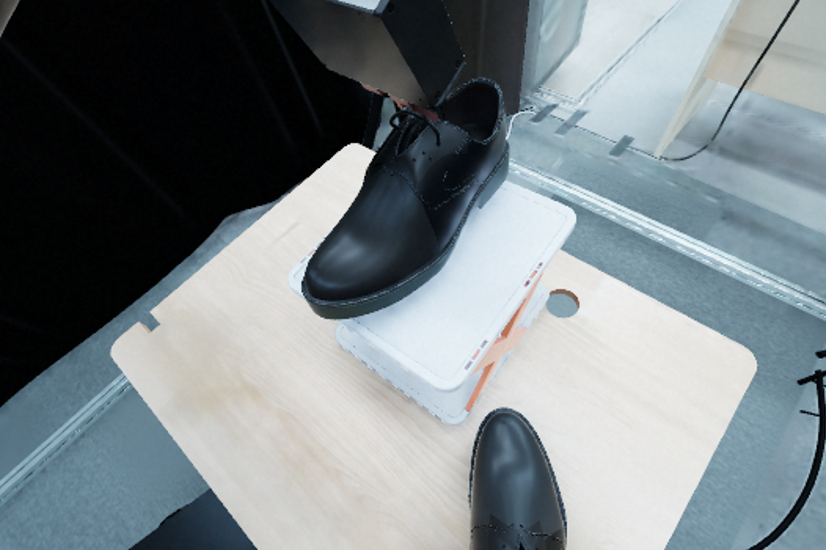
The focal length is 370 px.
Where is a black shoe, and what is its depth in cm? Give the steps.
Location: (405, 238)
Edge pixels: (350, 318), (488, 78)
Size in pixels = sqrt((488 - 350)^2 + (318 - 78)^2) = 277 px
True size: about 27.2 cm
Distance = focal length * true size / size in pixels = 370 * 27.2 / 277 = 36.3 cm
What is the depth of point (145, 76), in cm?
118.9
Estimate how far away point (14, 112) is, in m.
1.043
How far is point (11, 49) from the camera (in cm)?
97.1
